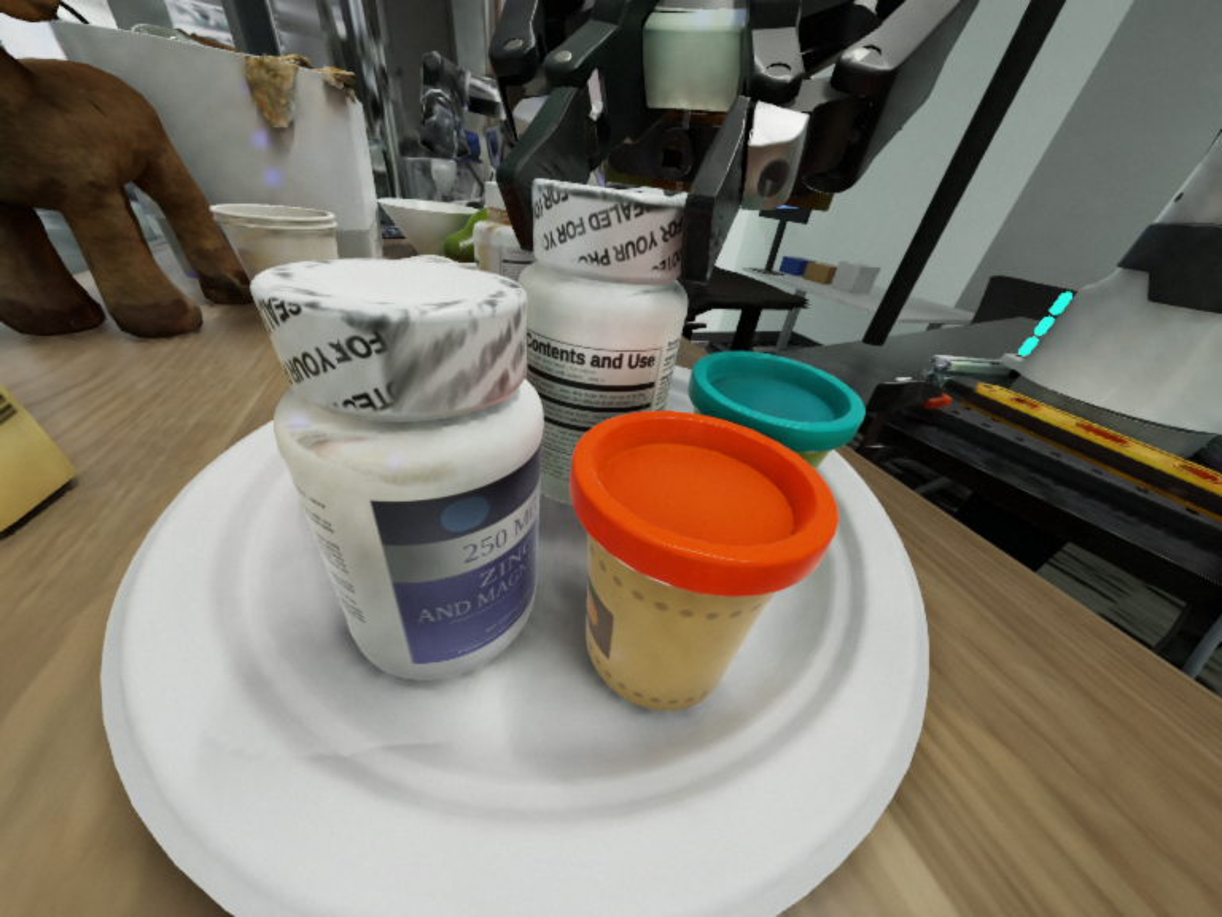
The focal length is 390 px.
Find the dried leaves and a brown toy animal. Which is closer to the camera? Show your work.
Dried leaves: pixel (263, 72), depth ≈ 26.0 cm
Brown toy animal: pixel (89, 140), depth ≈ 18.7 cm
Depths: 18.7 < 26.0
Closer to the camera: brown toy animal
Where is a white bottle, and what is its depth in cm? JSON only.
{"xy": [451, 534], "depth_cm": 6.7}
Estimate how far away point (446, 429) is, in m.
0.062
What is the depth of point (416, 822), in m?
0.059
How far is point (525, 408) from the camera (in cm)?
7.3
